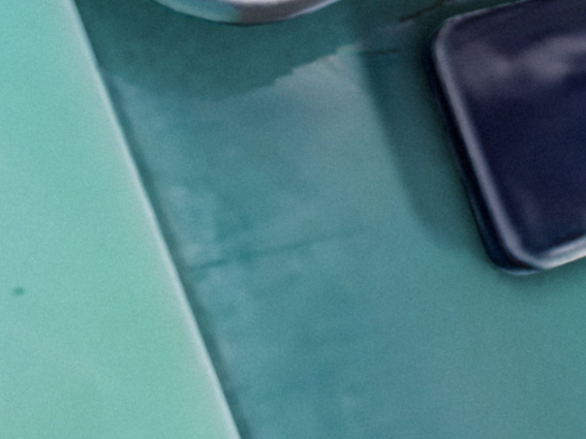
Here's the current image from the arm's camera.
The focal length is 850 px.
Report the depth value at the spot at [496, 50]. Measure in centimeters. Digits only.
22.5
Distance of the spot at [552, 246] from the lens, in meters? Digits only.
0.220
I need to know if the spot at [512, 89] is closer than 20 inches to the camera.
Yes
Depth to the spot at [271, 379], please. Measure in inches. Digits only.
8.1
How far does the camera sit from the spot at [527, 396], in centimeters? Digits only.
22.3
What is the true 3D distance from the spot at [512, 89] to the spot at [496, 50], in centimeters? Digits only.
1.1
